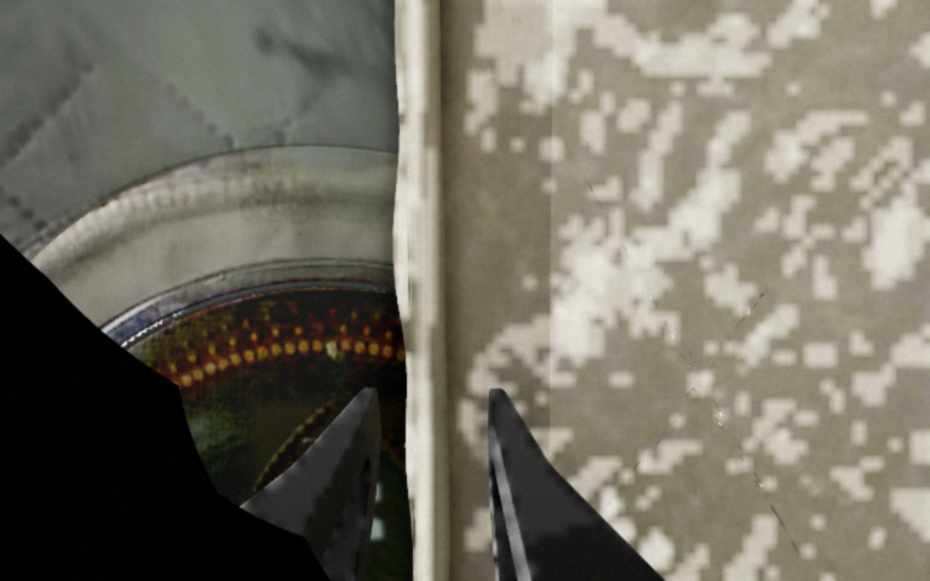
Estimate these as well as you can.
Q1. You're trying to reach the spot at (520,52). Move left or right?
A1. right

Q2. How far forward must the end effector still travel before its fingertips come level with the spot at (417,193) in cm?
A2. 4.2

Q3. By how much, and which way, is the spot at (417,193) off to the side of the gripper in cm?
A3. left 0.5

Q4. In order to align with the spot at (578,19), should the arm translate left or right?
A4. right

